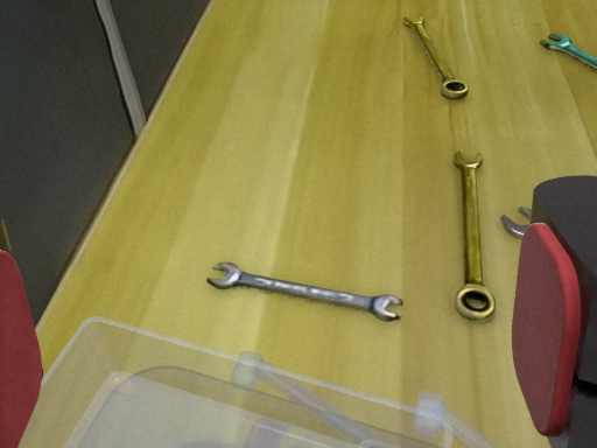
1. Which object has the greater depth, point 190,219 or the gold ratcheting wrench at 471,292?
point 190,219
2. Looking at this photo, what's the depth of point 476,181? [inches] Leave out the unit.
17.1
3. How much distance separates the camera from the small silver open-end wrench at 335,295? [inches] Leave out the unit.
14.3
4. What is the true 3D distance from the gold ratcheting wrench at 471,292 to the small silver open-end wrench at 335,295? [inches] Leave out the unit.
3.2
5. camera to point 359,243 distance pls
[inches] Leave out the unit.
15.8
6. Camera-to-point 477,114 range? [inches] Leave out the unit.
19.8
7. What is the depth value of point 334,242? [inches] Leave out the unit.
15.9
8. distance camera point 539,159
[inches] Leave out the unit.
18.0
